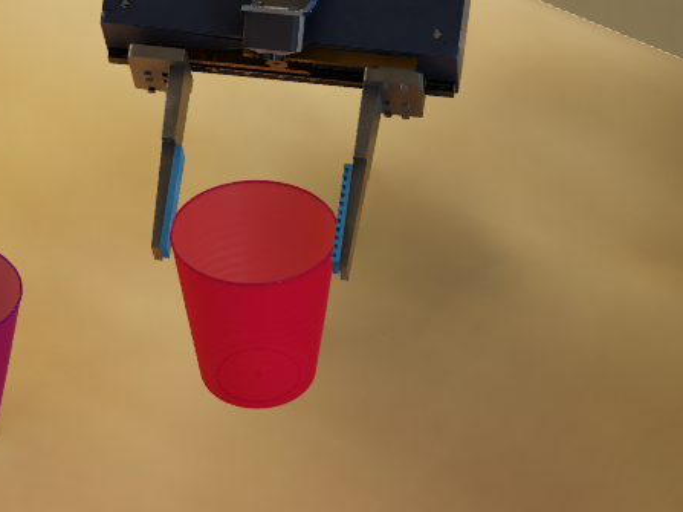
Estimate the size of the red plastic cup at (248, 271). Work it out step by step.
True span ≈ 10.1 cm
Opposite edges: (236, 406), (257, 180)
Span in pixels = sqrt((257 - 236)^2 + (406 - 180)^2) = 227 px
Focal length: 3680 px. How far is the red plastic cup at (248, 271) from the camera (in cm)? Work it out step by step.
Depth = focal length * true span / span in pixels = 3680 * 10.1 / 227 = 163.7 cm
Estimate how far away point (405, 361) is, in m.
1.86
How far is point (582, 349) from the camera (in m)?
1.88
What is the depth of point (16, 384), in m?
1.83
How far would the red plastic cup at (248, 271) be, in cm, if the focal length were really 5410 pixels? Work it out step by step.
Depth = focal length * true span / span in pixels = 5410 * 10.1 / 227 = 240.7 cm
